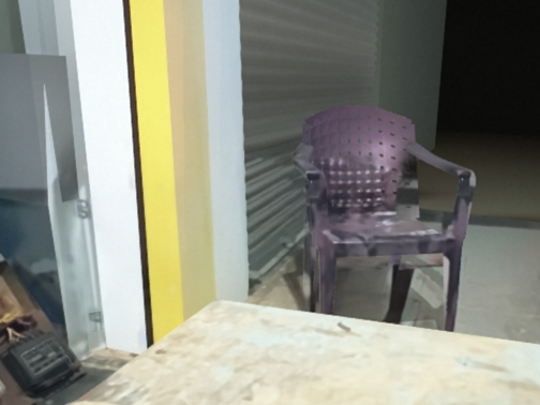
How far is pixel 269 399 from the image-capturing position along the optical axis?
1.384 ft

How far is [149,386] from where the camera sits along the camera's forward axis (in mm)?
444

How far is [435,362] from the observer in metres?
0.47

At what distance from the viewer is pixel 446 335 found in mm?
526

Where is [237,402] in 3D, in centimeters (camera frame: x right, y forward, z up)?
(-2.4, 41.8, -15.2)

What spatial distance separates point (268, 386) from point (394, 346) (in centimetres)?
13.2

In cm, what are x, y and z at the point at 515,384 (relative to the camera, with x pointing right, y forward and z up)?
(19.8, 43.6, -14.8)

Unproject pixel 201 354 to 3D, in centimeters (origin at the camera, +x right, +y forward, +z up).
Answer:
(-5.9, 49.7, -13.6)

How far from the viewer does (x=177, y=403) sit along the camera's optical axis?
0.42 metres

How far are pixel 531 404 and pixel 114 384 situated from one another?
1.055 ft

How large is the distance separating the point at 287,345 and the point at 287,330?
3.2 cm

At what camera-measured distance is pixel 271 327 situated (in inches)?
21.67

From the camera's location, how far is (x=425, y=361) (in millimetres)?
476

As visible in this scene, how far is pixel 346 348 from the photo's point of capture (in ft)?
1.65

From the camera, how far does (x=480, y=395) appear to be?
0.42m
